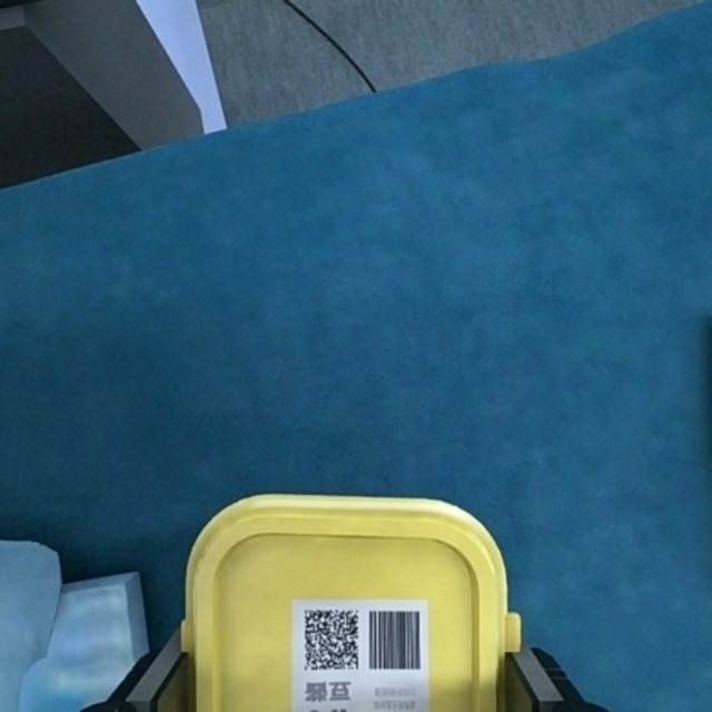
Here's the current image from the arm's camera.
greater camera distance (the point at (x=585, y=372), the point at (x=234, y=75)) = point at (x=234, y=75)
the point at (x=579, y=277) vs the point at (x=292, y=664) nearer camera = point at (x=292, y=664)
viewer distance to the point at (x=221, y=268) (millimeters) = 234
camera depth of the point at (x=134, y=490) (millimeters) = 228
distance camera to the point at (x=164, y=352) (millimeters) = 232
